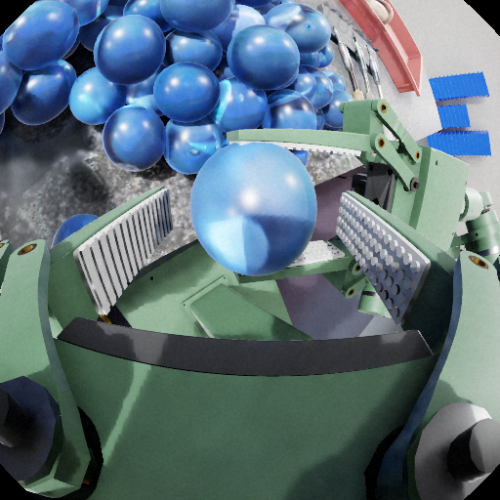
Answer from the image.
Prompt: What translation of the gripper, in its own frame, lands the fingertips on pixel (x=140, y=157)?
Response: 102 millimeters to the left, 25 millimeters up and 69 millimeters forward to get there.

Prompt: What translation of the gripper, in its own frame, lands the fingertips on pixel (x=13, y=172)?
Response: 255 millimeters to the left, 43 millimeters up and 30 millimeters forward to get there.

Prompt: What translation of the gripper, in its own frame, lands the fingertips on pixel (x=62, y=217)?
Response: 200 millimeters to the left, 20 millimeters down and 49 millimeters forward to get there.

